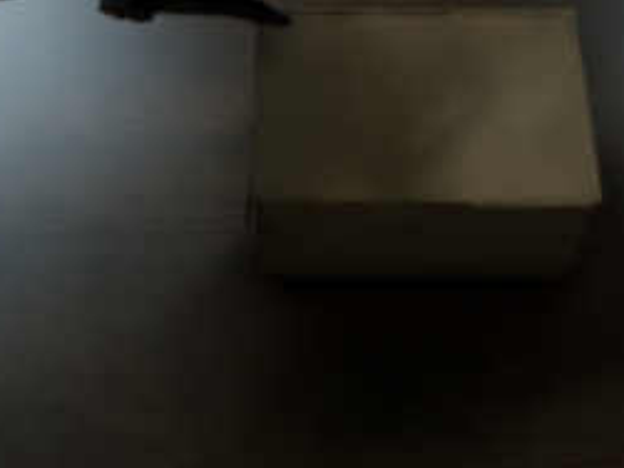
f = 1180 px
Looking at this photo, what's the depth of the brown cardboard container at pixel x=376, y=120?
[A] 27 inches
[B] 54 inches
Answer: A
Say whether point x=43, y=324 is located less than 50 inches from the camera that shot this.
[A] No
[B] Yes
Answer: B
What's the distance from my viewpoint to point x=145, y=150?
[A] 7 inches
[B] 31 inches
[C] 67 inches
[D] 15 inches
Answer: B
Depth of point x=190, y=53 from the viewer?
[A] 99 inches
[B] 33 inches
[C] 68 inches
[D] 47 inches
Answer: B
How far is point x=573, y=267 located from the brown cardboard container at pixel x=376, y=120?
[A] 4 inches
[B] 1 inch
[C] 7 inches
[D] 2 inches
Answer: C
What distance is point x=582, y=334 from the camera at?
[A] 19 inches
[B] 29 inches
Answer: B
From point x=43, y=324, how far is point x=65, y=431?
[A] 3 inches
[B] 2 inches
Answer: A
